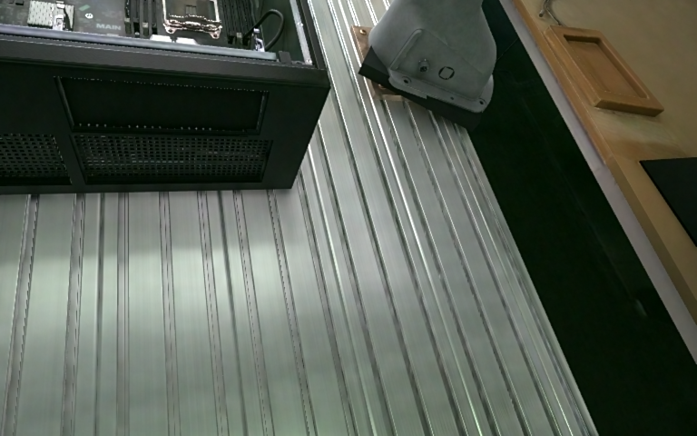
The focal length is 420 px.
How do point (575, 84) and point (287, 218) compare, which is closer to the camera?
Point (287, 218)
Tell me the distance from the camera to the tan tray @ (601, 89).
41.0in
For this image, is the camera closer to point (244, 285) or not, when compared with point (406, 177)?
Yes
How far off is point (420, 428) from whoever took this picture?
17.2in
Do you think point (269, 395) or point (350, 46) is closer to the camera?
Point (269, 395)
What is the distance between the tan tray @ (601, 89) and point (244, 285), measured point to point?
40.2in
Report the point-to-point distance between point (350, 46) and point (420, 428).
22.5in
